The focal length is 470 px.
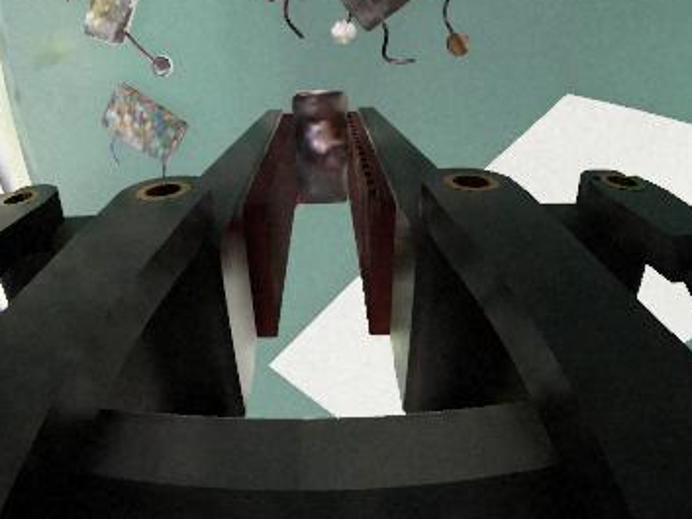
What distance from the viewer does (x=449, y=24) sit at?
12.9 cm

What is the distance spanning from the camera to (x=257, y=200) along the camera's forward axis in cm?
6.0

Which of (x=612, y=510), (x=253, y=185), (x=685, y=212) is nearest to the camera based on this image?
(x=612, y=510)

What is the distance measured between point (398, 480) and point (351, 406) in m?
0.194

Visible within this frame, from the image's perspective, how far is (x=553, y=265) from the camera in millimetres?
31

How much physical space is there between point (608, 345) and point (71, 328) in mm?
31

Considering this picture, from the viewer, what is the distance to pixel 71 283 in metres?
0.029

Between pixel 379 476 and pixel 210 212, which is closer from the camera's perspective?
pixel 379 476

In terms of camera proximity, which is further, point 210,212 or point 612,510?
point 210,212

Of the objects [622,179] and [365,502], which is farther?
[622,179]

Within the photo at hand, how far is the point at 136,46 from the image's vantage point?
0.446 feet

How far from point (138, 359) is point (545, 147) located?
0.463 feet

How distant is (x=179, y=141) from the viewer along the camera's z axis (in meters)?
0.152

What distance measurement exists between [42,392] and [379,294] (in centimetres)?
4.9

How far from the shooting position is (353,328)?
186mm

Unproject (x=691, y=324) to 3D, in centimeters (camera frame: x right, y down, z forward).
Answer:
(16.1, 3.3, 17.8)

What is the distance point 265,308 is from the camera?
2.57 inches

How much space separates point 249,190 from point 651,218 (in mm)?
50

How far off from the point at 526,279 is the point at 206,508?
0.024 meters

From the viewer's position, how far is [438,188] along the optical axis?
0.046 metres

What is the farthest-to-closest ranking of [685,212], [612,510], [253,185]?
1. [253,185]
2. [685,212]
3. [612,510]

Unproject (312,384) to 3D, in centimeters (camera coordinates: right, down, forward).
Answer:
(-1.4, 5.6, 20.2)

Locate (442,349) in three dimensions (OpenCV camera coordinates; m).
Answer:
(0.011, 0.010, 0.051)
